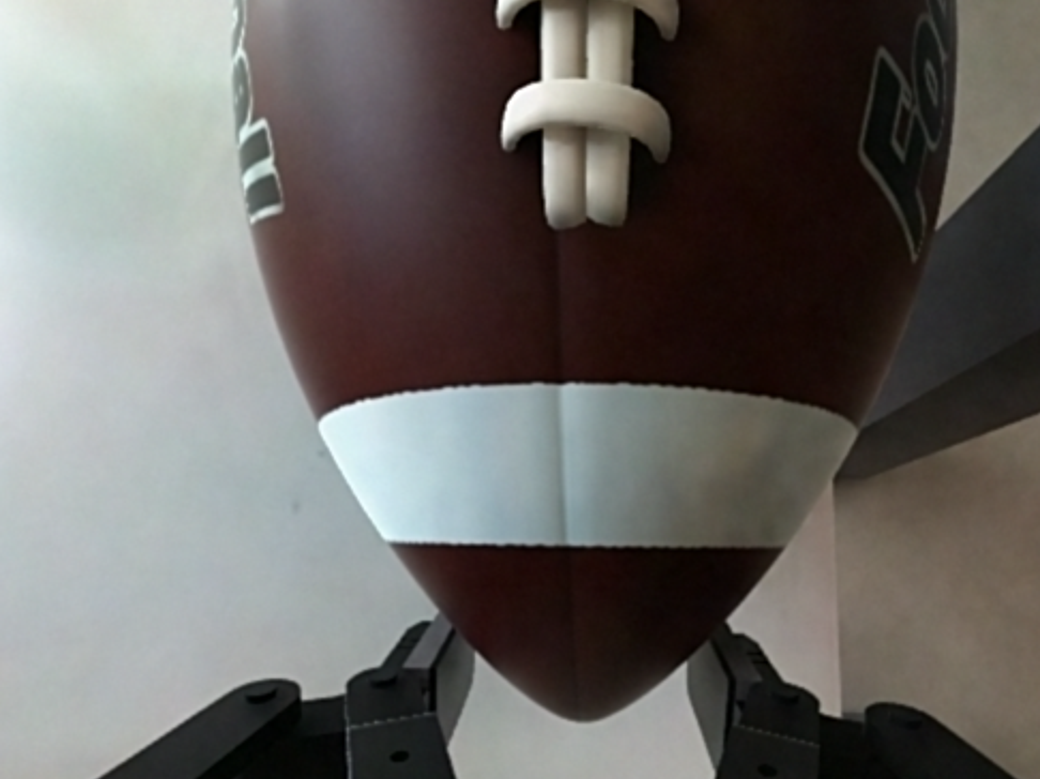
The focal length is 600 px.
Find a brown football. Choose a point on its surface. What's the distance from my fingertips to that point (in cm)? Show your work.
Where the fingertips would meet: at (581, 650), depth ≈ 14.8 cm
Brown football: at (553, 206), depth ≈ 7.3 cm
Ahead = object depth - fingertip depth = 7.3 - 14.8 = -7.5 cm
Right of the fingertips ≈ -0.3 cm
Down from the fingertips ≈ -7.6 cm
Straight-line distance = √(ahead² + right² + down²) = √((-7.5)² + (-0.3)² + (-7.6)²) = 10.7 cm
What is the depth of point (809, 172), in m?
0.079
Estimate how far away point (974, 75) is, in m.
1.107
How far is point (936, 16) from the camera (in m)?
0.090
